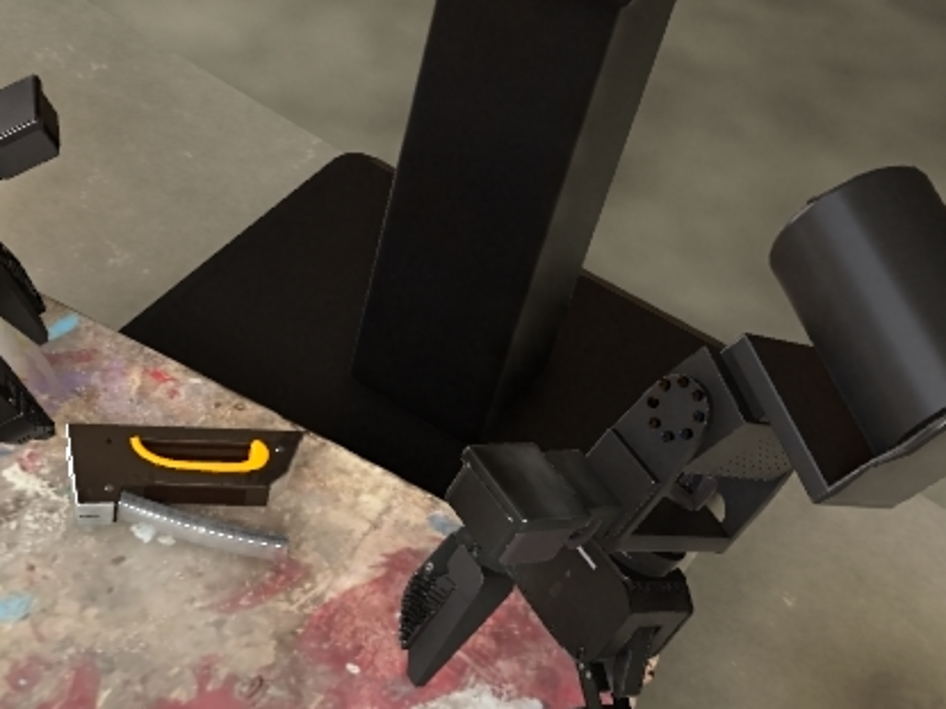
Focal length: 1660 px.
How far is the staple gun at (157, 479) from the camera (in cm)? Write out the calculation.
True span ≈ 15.1 cm
Endpoints: (66, 468), (280, 495)
Span in the image = √((280 − 66)² + (495 − 468)²) = 216 px
Distance = focal length × true span ÷ span in the image = 1660 × 15.1 ÷ 216 = 116.0 cm
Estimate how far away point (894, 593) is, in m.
1.882
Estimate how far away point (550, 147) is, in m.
1.331
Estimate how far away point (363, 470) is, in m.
1.215
